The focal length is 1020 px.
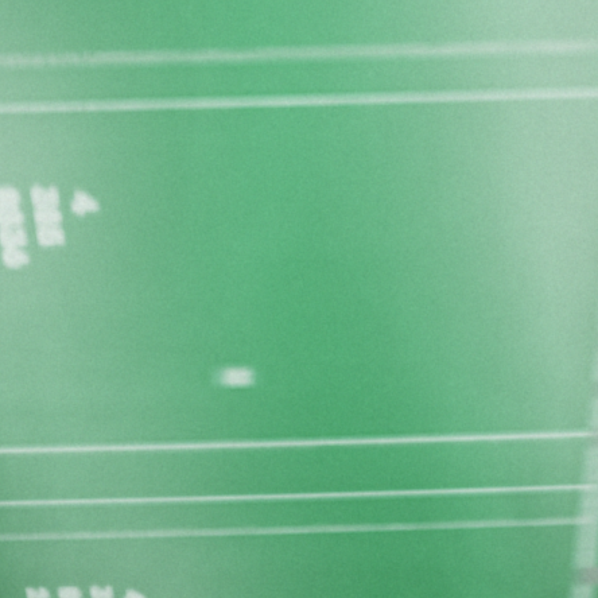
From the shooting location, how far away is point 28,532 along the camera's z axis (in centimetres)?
9.3

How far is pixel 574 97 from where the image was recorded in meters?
0.077

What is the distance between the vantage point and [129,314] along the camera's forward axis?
8.4 cm

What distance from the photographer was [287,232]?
81mm

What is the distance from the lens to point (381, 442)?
3.50 inches

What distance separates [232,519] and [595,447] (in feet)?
0.109

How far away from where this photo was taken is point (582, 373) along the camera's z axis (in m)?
0.086

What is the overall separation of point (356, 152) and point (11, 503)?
0.145ft

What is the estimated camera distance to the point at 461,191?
80 mm

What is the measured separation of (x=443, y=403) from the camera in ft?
0.287

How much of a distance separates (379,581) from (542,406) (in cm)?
2.3

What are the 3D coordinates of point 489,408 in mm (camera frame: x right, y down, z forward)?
(16, 9, 88)

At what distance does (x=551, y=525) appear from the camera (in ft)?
0.304

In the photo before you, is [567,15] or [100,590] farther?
[100,590]

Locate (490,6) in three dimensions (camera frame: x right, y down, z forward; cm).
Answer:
(1.4, -2.1, 7.5)

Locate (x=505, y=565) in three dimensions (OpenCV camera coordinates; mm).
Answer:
(19, 25, 94)

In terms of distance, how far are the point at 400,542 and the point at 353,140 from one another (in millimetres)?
38
